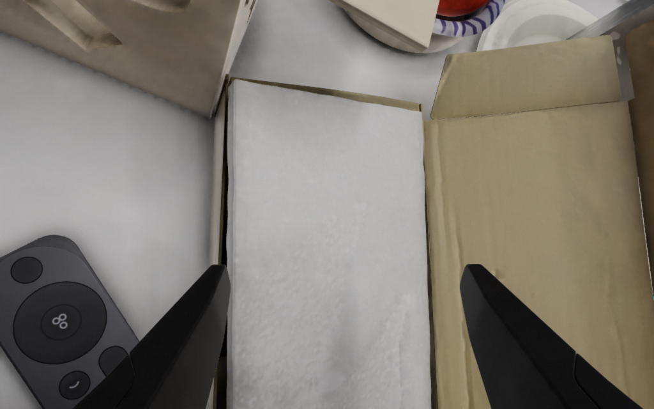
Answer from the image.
Query: What's the distance from my viewpoint to point (x=410, y=25)? (in meters) A rough figure will do.
Result: 0.15
Query: whats closer to the camera point (x=515, y=41) or point (x=410, y=375)
Result: point (x=410, y=375)
Query: For point (x=447, y=97) and point (x=14, y=181), whose distance to the camera is larger?
Result: point (x=447, y=97)
Query: What depth would a depth sensor at the camera report for point (x=428, y=320)? (in meters) A rough figure will do.
Result: 0.23
Query: So how far away from us is point (x=148, y=191) in this picture? (in meters) A rough figure will do.
Result: 0.23
Query: Checking: how far is point (x=515, y=41) from point (x=410, y=375)? (in meters) A rough figure will do.
Result: 0.30
